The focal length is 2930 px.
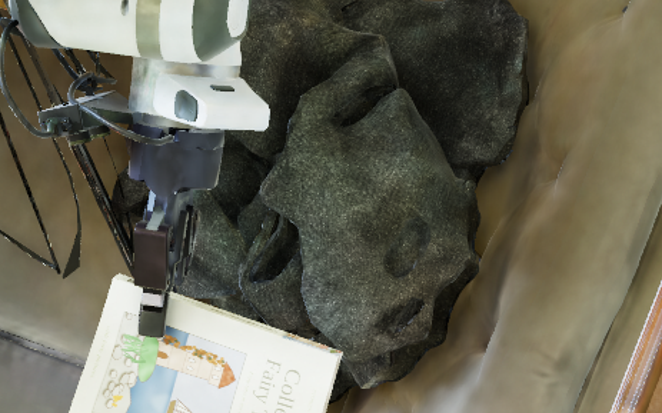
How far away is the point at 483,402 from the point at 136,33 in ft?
1.51

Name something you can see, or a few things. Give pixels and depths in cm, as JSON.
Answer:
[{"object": "white book", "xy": [162, 397], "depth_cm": 242.5}]

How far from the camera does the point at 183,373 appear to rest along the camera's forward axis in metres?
2.42

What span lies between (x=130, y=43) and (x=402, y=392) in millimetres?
538

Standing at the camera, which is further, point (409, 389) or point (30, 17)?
point (409, 389)

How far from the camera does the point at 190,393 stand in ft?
7.95

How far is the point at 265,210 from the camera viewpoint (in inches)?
102.20

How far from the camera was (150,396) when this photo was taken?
2.42 meters

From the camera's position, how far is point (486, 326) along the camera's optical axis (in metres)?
2.57

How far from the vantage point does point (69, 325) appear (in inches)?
109.14

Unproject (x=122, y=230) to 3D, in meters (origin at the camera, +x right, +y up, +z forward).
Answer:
(-0.189, -0.022, 2.659)

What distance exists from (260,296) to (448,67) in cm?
31.2

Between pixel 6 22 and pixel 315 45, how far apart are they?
1.328ft

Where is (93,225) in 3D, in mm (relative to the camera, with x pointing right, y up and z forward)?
(-224, -18, 2770)

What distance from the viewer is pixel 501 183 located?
267.4 centimetres

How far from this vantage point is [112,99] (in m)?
2.42

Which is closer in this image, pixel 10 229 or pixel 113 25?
pixel 113 25

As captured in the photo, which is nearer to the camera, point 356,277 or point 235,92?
point 235,92
